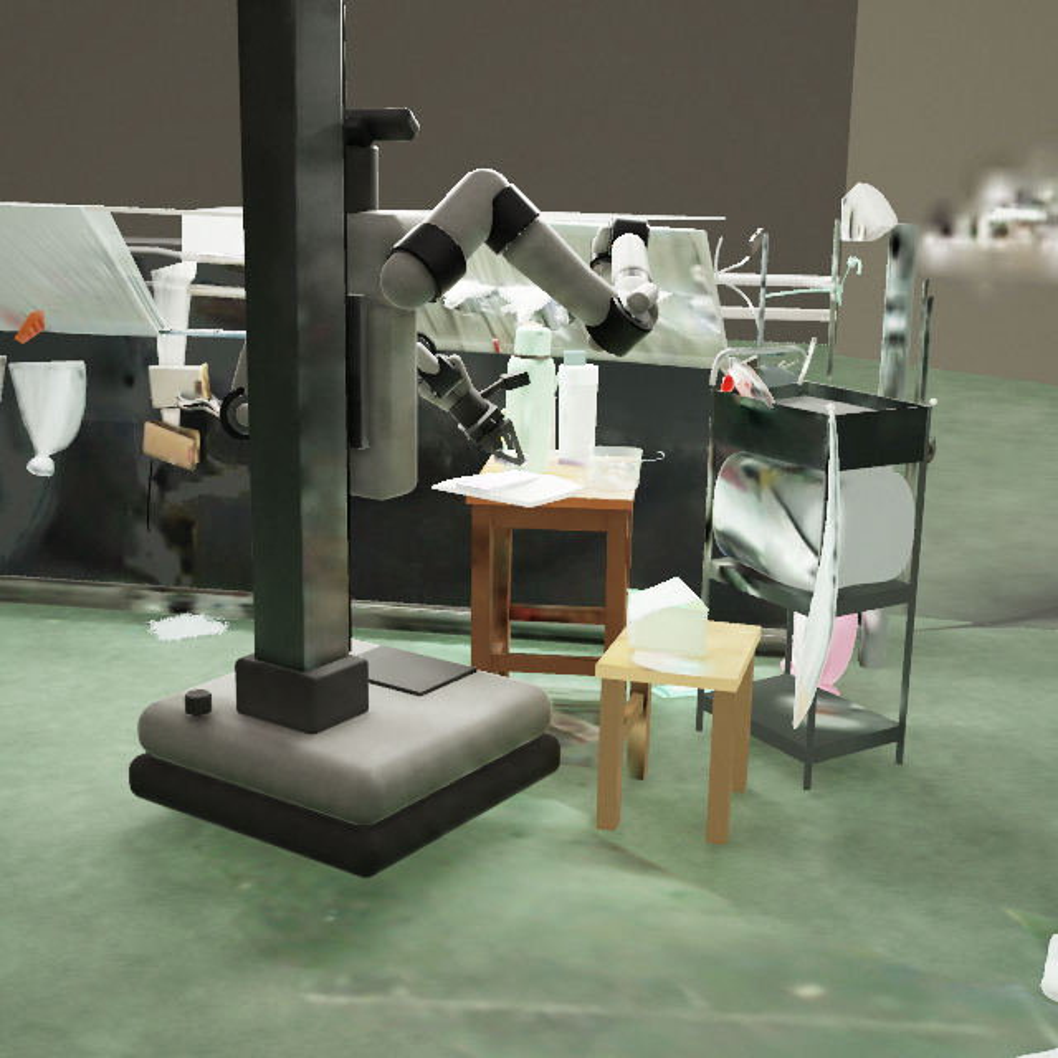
<question>Could you tell me whether the tissue pack at pixel (668, 602) would fit into a gap 0.08 m wide? Return a boolean.</question>
<answer>False</answer>
<question>From the black floor rail at pixel (235, 602), how far is the low wooden stool at pixel (728, 769)? In m, please. No need to be exact.</question>
<answer>1.4 m</answer>
<question>The black floor rail at pixel (235, 602) — depth? In m, please. No need to be exact.</question>
<answer>3.3 m</answer>
